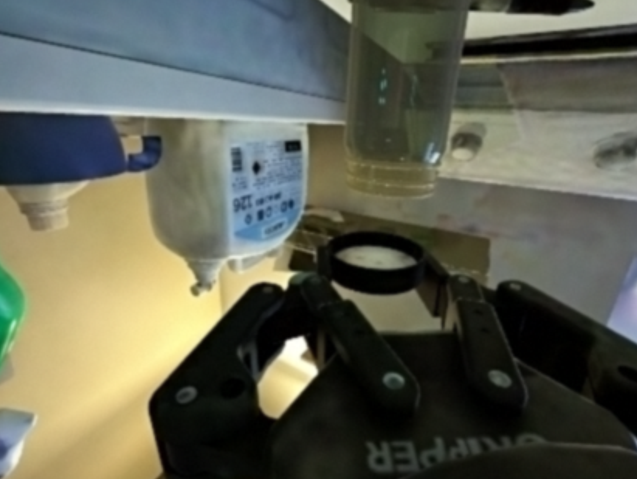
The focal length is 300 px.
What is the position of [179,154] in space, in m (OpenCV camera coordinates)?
(-0.167, -0.108, 0.369)

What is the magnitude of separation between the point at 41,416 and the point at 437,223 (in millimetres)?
1283

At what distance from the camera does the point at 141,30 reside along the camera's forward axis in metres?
0.202

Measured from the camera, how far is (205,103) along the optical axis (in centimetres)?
25.7

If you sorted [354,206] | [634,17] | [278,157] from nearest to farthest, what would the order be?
1. [634,17]
2. [278,157]
3. [354,206]

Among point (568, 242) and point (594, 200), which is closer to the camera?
point (594, 200)

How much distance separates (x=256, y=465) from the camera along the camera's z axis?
69mm

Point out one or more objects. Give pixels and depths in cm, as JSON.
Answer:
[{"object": "translucent jar", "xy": [413, 39], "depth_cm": 10.1}, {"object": "jar lid", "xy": [360, 258], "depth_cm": 16.2}]

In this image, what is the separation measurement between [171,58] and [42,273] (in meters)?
0.923

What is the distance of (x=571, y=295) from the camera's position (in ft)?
2.335

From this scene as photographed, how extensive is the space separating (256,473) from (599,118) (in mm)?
432

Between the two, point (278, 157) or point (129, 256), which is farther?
point (129, 256)

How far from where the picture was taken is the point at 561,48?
234 mm

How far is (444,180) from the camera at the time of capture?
2.577 ft

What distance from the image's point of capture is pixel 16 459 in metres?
0.244

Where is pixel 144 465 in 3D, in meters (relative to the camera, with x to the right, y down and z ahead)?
(-0.706, 0.925, 1.329)

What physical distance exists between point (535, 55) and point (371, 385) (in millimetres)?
320

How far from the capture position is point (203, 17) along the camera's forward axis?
0.238m
